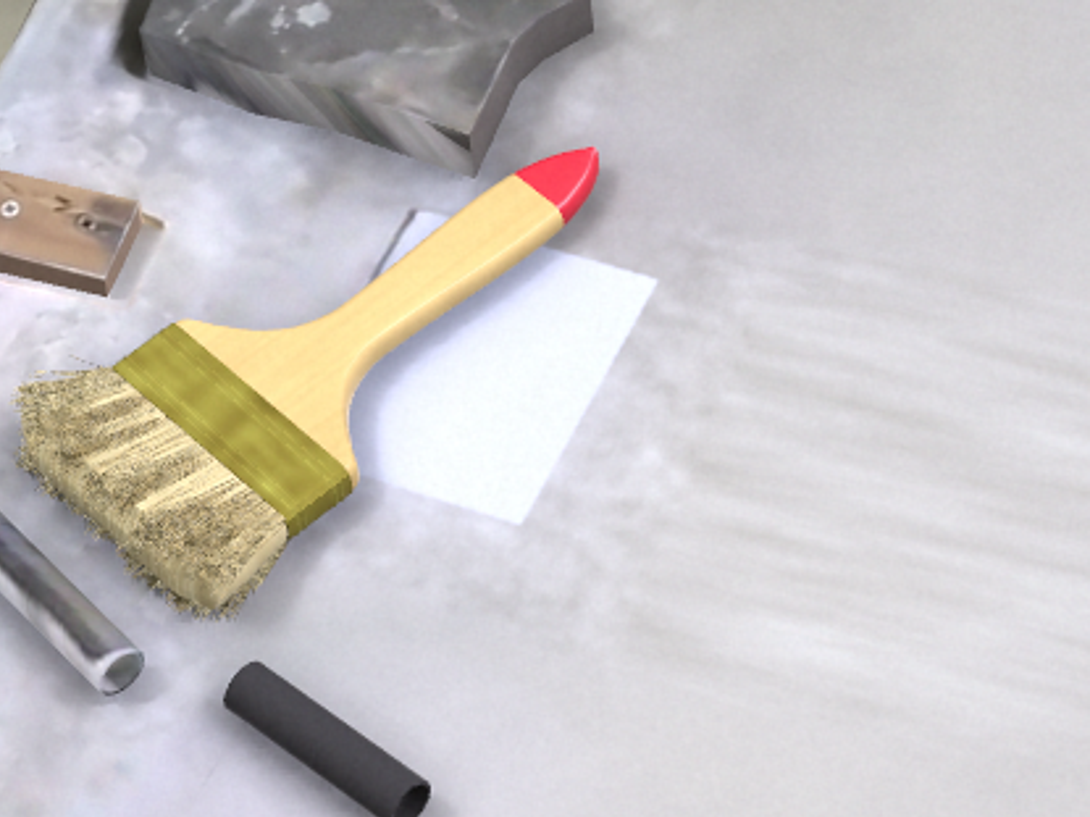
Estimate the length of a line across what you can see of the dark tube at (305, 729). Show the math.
Physical size ≈ 6.2 cm
Edge pixels: (233, 677), (419, 812)
Size in pixels = √((419 - 233)² + (812 - 677)²) = 230 px
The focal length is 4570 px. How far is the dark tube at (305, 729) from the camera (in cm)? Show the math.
Depth = focal length · physical size / size in pixels = 4570 · 6.2 / 230 = 123.2 cm
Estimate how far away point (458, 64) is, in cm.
132.7
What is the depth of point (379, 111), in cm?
132.4
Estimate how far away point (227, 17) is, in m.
1.350
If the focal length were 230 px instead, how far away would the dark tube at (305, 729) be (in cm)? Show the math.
Depth = focal length · physical size / size in pixels = 230 · 6.2 / 230 = 6.2 cm
